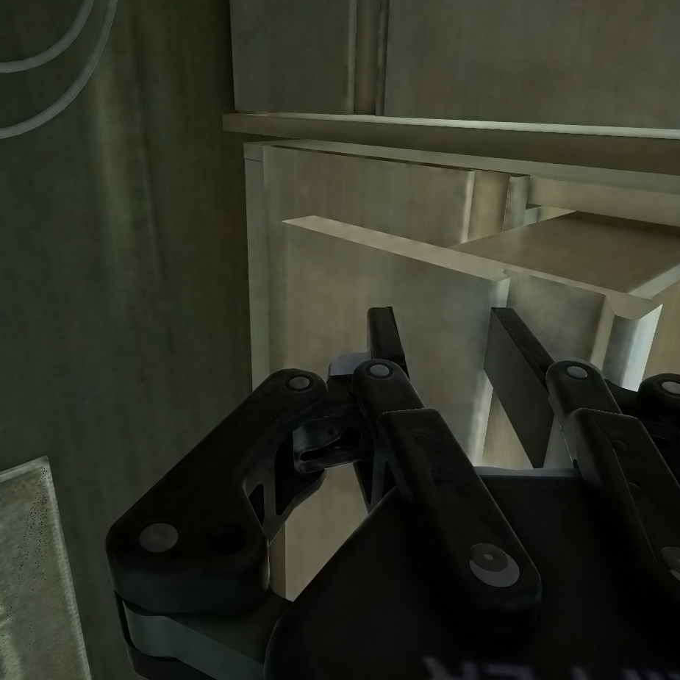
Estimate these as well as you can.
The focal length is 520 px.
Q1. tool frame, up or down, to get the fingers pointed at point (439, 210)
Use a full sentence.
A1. In the gripper's own frame, pointing straight at point (439, 210) requires the gripper to move down.

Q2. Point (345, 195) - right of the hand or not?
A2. no

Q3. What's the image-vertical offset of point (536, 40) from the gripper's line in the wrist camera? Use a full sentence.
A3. The end-effector-frame vertical offset from the gripper line to point (536, 40) comes out to 0.095 meters up.

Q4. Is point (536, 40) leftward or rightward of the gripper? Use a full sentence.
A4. With respect to the fingers, point (536, 40) is located on the right.

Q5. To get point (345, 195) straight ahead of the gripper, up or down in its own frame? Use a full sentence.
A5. To aim directly at point (345, 195), the end effector must shift, in its own frame, down.

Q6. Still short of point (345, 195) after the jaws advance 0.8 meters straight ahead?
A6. no

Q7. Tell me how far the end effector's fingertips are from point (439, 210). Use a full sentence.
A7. Right now, point (439, 210) is 0.270 meters from the gripper tips.

